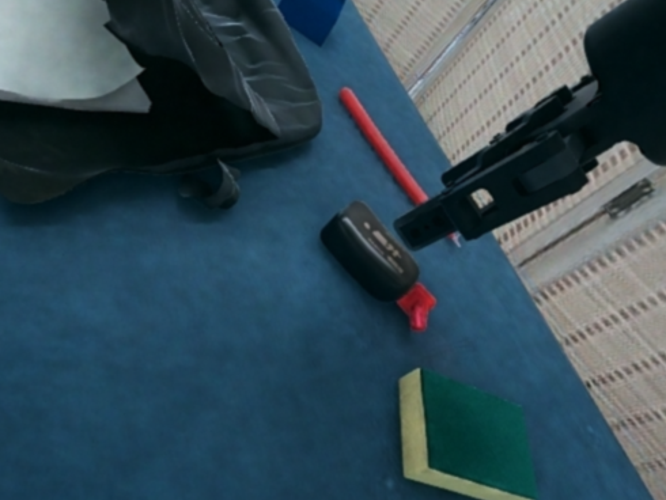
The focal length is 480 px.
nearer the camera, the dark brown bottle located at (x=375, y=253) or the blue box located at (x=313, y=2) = the dark brown bottle
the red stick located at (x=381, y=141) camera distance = 50 cm
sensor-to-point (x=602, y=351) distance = 57 cm
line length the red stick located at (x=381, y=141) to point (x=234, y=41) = 17 cm
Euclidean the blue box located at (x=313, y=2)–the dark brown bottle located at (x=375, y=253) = 33 cm
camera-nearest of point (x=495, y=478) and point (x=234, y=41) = point (x=495, y=478)
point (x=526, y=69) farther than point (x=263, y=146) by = 29 cm
